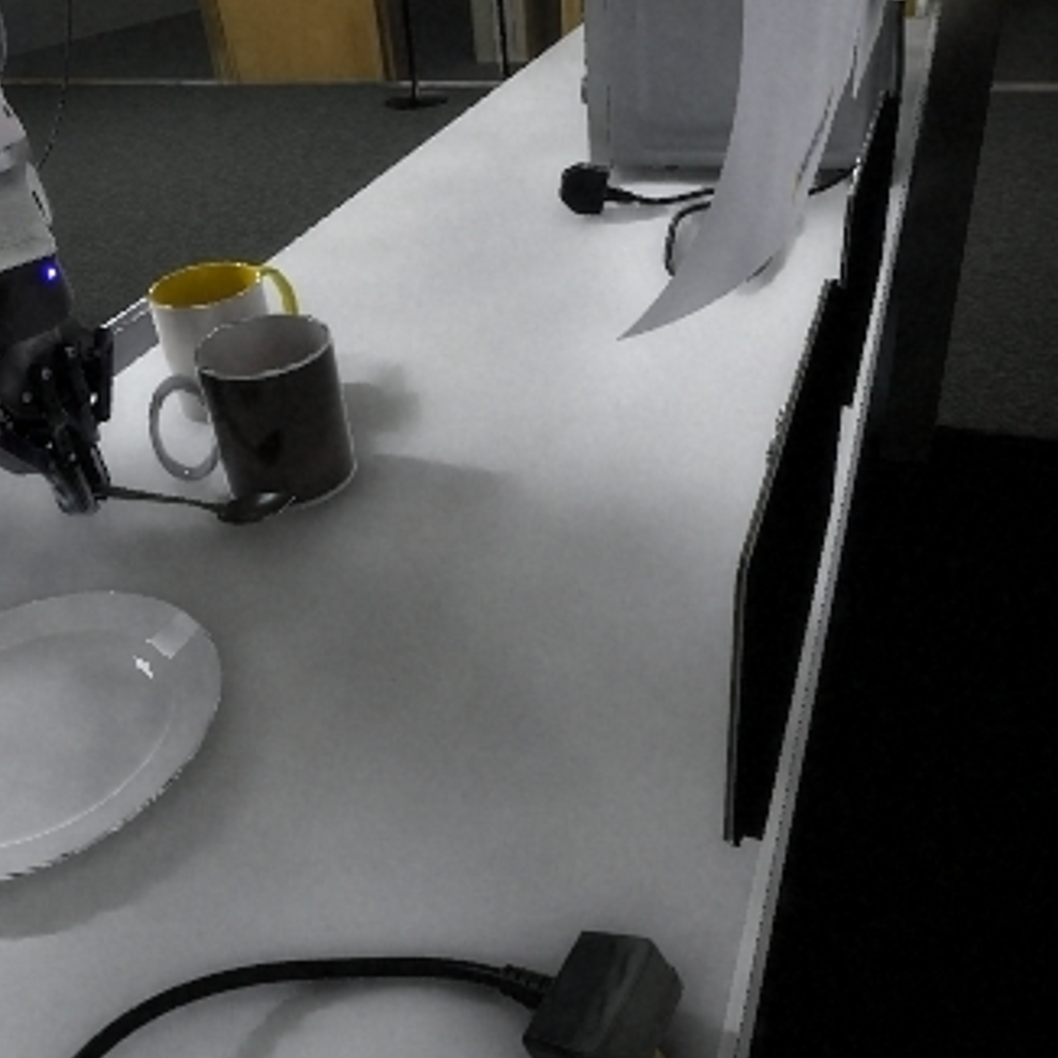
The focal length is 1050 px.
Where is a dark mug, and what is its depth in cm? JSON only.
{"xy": [290, 358], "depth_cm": 71.3}
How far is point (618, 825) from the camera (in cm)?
45.5
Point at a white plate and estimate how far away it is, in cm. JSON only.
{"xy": [11, 731], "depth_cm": 53.3}
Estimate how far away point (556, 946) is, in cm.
41.2
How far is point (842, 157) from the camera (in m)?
1.05
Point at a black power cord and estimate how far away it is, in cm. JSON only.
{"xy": [608, 1004], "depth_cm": 34.9}
